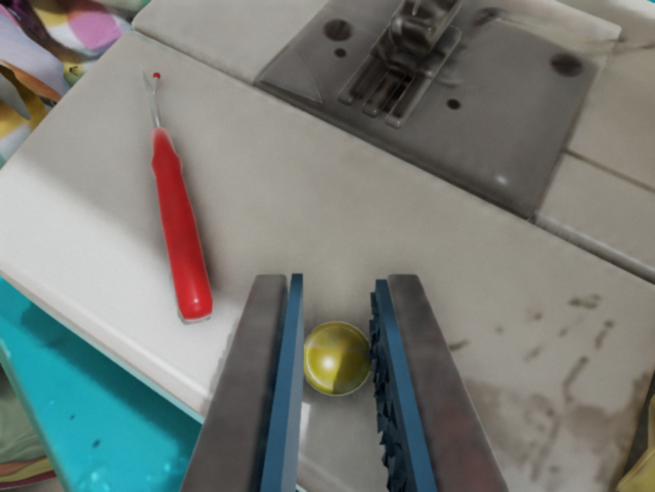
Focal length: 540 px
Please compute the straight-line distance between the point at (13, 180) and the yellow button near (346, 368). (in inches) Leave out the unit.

4.2

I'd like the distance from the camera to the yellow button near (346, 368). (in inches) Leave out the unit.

4.1

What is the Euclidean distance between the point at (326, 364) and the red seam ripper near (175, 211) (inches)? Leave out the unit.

2.1

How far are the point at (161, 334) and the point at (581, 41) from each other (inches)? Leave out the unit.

5.7

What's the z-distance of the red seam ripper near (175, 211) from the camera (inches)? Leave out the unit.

5.1

